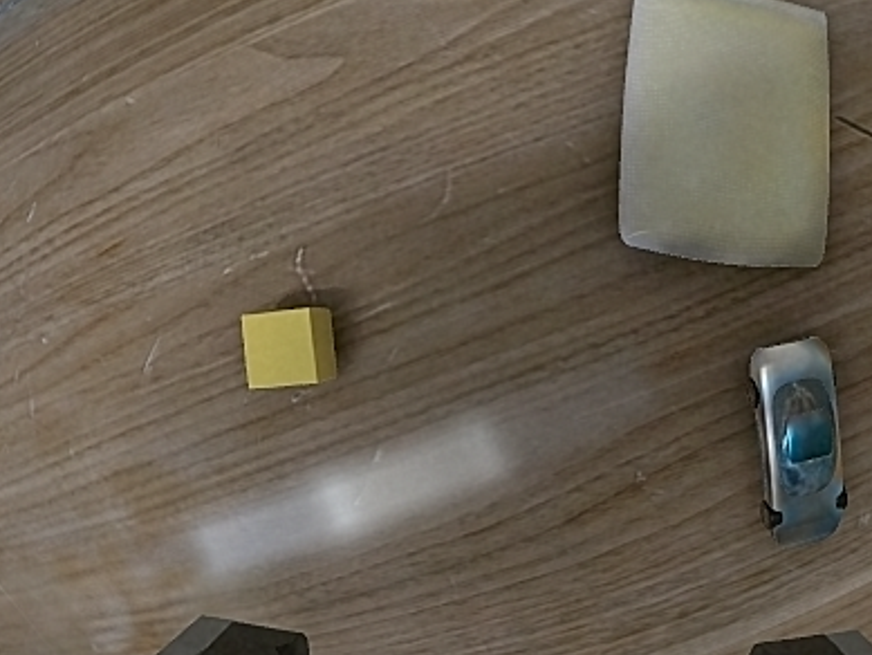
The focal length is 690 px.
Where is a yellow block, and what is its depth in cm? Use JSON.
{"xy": [283, 360], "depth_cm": 21.5}
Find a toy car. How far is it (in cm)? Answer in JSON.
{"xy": [794, 454], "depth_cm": 21.1}
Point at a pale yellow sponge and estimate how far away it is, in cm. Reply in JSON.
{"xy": [754, 142], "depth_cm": 22.0}
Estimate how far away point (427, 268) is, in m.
0.240
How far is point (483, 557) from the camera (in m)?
0.232
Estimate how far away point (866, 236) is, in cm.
23.2
